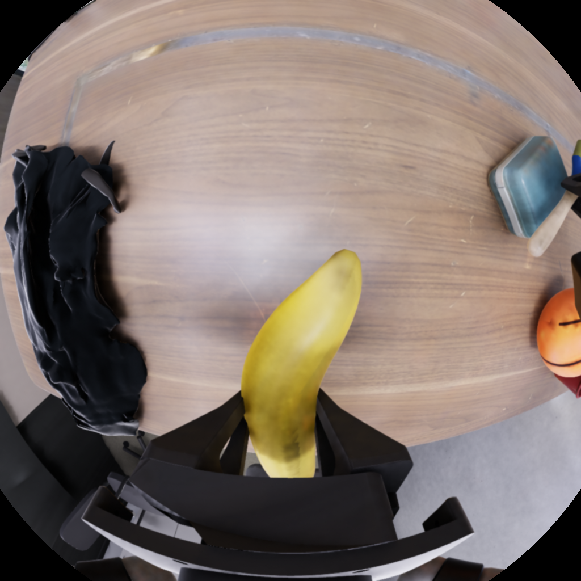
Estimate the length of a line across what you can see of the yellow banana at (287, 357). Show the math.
True size ≈ 3.5 cm
Endpoints: (250, 348), (327, 368)
Size in the image = √((327 − 250)² + (368 − 348)²) = 80 px
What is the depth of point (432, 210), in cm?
18.0
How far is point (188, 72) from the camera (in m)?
0.144
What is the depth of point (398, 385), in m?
0.229
